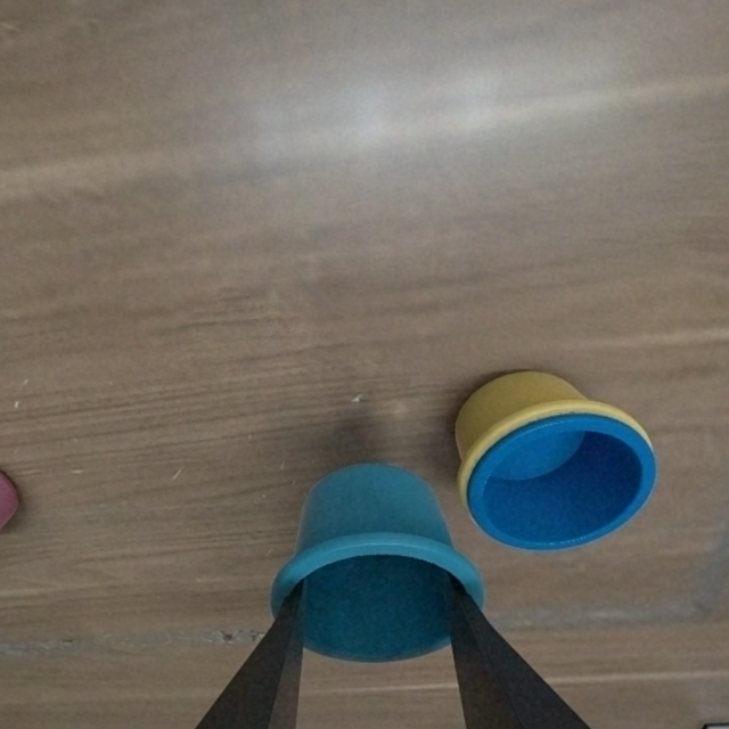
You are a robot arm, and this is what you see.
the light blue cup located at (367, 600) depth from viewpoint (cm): 17.0
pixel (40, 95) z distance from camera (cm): 13.6
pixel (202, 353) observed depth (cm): 19.2
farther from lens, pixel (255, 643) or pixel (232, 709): pixel (255, 643)
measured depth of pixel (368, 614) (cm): 16.6
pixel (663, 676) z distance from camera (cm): 35.7
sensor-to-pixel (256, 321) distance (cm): 18.4
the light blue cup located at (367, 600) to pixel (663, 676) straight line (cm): 36.9
